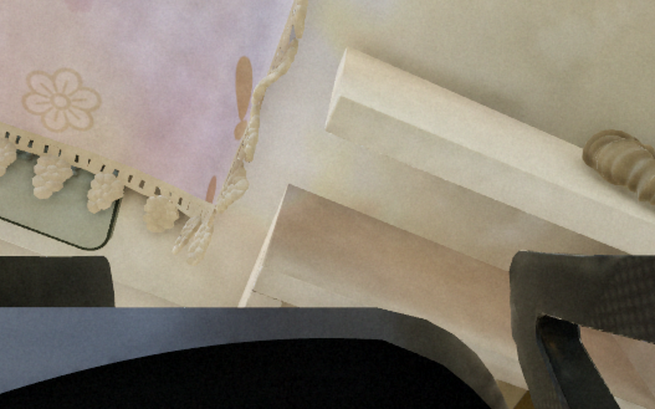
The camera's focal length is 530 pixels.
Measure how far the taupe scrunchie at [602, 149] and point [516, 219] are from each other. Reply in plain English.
The distance is about 96 mm.
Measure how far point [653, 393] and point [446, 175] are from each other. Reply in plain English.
The distance is about 189 mm.
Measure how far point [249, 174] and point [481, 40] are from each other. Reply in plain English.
The distance is about 159 mm.
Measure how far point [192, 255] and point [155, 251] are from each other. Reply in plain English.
The distance is about 81 mm.
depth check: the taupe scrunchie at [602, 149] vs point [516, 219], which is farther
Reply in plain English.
Point [516, 219], I'd say.
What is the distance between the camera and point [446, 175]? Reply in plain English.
About 204 mm.
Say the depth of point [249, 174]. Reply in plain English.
About 340 mm from the camera.
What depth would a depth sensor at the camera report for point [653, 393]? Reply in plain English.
About 285 mm from the camera.
